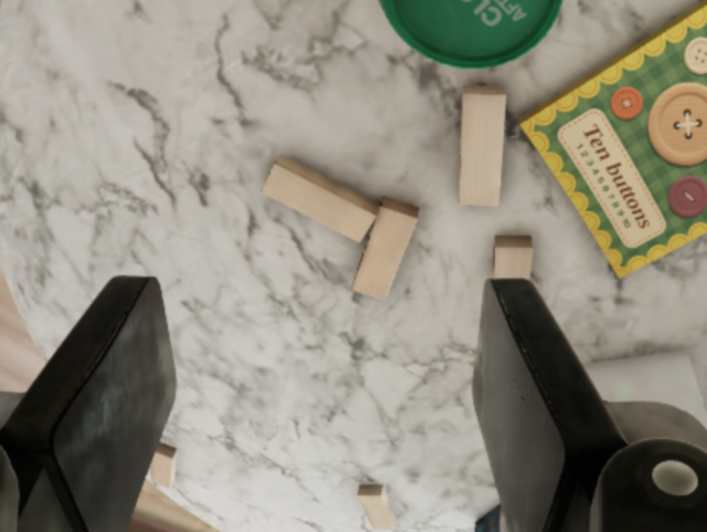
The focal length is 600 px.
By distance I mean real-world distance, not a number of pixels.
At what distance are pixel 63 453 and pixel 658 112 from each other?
0.36 m

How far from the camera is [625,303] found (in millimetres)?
419

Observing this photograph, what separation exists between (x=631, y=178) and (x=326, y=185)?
197 millimetres

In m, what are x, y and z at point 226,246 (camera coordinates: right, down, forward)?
(-0.096, -0.014, 0.451)

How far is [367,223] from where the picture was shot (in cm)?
39.8

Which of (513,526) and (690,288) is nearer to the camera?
(513,526)

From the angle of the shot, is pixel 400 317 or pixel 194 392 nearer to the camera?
pixel 400 317

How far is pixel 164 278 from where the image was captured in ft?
1.59

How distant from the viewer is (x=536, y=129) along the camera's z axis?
344 millimetres

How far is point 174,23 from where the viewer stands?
1.151ft

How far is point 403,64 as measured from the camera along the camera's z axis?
1.131 ft

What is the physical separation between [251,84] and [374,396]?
0.29 metres

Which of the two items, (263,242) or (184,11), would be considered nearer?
(184,11)

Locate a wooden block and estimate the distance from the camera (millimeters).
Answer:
[379, 269], 419 millimeters

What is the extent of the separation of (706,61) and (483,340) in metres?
0.31

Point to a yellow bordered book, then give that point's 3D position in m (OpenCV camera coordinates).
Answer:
(694,126), at (0.207, -0.081, 0.319)

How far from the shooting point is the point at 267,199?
419 mm

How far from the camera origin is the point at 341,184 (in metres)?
0.40

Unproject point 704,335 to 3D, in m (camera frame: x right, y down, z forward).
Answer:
(0.279, 0.060, 0.425)
